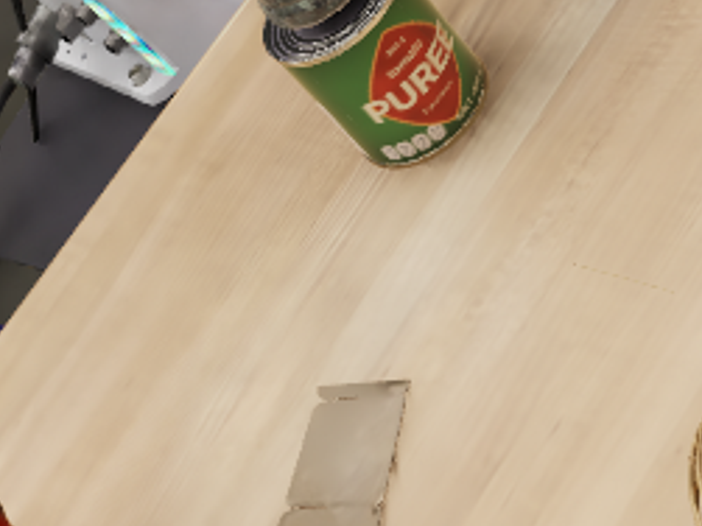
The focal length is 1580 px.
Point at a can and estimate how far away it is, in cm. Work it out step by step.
Location: (420, 62)
Opposite edges: (324, 111), (441, 12)
Size in pixels = sqrt((441 - 324)**2 + (111 - 12)**2) = 153 px
True size ~ 6.4 cm
Depth = focal length * true size / size in pixels = 1580 * 6.4 / 153 = 66.1 cm
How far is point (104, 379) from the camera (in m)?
0.722
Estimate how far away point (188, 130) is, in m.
0.805
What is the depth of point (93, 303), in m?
0.764
